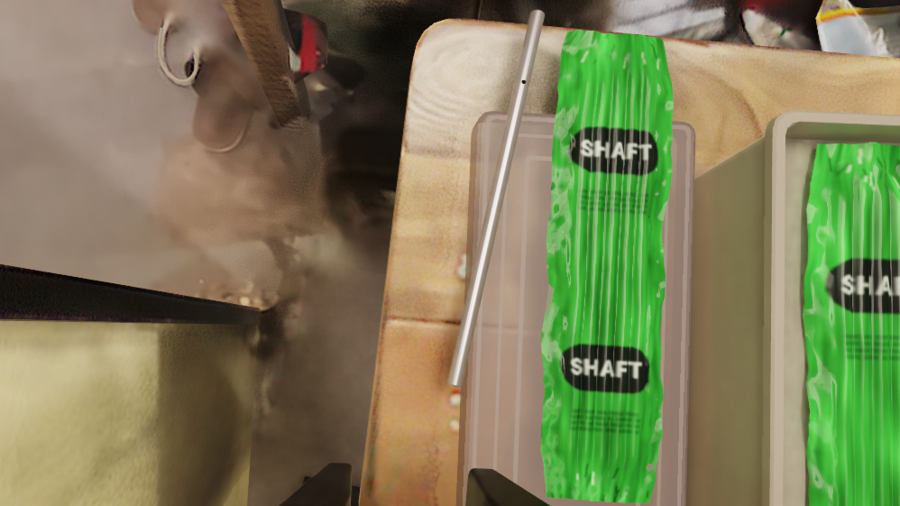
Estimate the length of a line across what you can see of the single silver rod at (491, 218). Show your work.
True size ≈ 20.4 cm
Opposite edges: (454, 385), (538, 10)
Size in pixels = √((538 - 454)² + (385 - 10)²) = 384 px
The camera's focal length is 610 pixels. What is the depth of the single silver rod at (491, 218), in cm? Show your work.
Distance = focal length · true size / size in pixels = 610 · 20.4 / 384 = 32.4 cm
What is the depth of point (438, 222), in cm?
35.0
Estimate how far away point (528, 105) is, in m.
0.35
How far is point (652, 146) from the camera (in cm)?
32.6
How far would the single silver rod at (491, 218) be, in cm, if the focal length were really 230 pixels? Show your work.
Distance = focal length · true size / size in pixels = 230 · 20.4 / 384 = 12.2 cm
